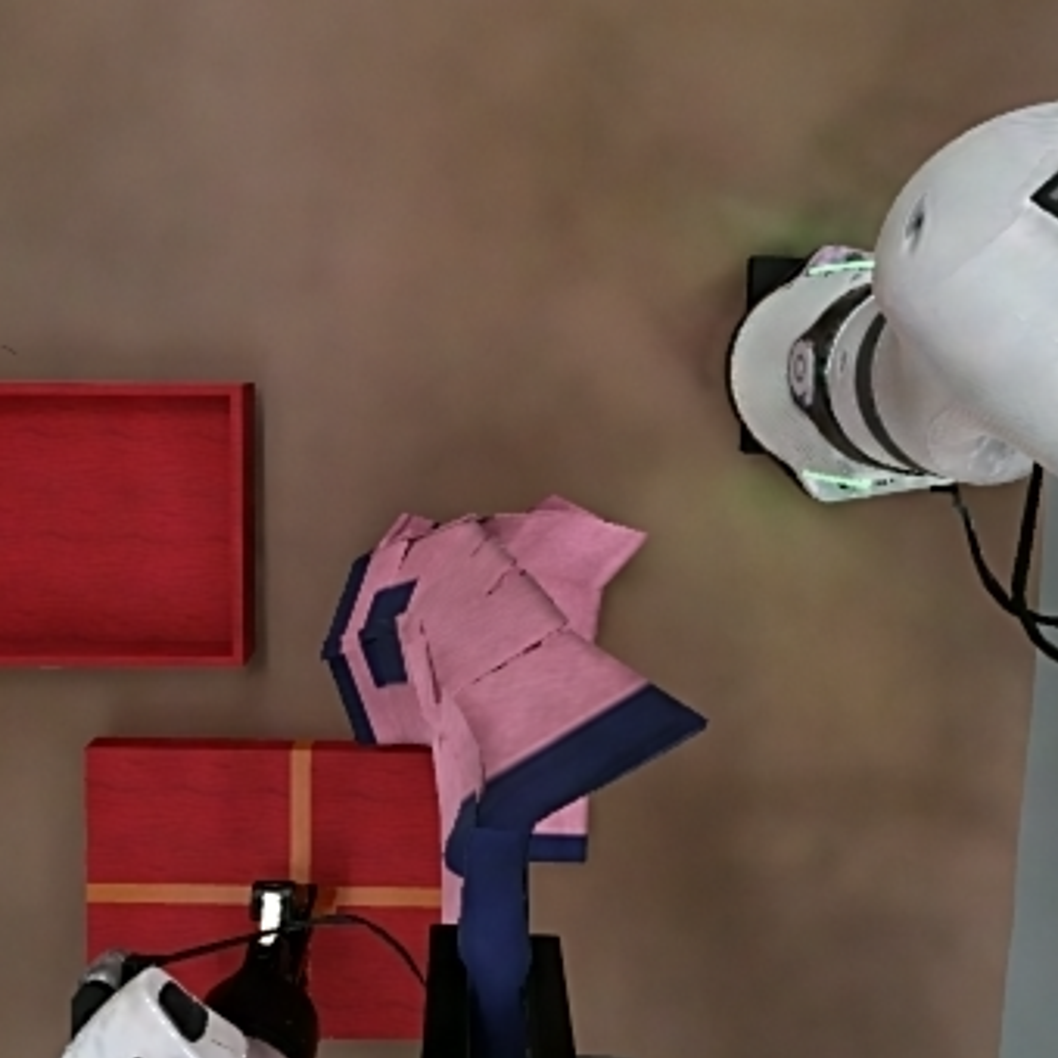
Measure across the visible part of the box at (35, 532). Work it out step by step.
True size ≈ 20.8 cm
Opposite edges: (35, 383), (35, 665)
Size in the image = 665 - 383 = 282 px
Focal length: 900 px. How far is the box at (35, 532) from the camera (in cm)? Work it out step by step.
Distance from the camera = focal length * true size / size in the image = 900 * 20.8 / 282 = 66.4 cm
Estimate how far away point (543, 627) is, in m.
0.271
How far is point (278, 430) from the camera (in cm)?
69.6
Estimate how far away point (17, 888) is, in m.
0.710
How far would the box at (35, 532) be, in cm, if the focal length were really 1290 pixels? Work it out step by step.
Distance from the camera = focal length * true size / size in the image = 1290 * 20.8 / 282 = 95.1 cm
